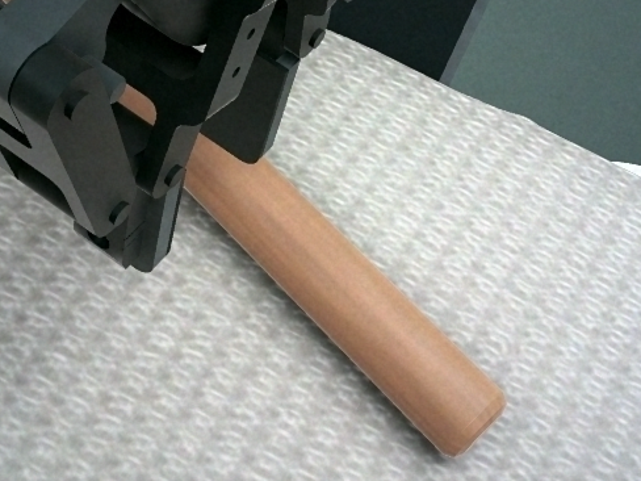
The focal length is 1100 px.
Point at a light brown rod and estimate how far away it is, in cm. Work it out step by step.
Location: (445, 405)
Edges: (308, 316), (367, 257)
Size in the image = sqrt((367 - 308)^2 + (316 - 257)^2) = 83 px
Physical size ≈ 2.5 cm
Distance from the camera = focal length * physical size / size in the image = 1100 * 2.5 / 83 = 33.1 cm
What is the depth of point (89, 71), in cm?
16.1
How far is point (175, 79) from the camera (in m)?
0.203
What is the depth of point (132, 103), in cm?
35.5
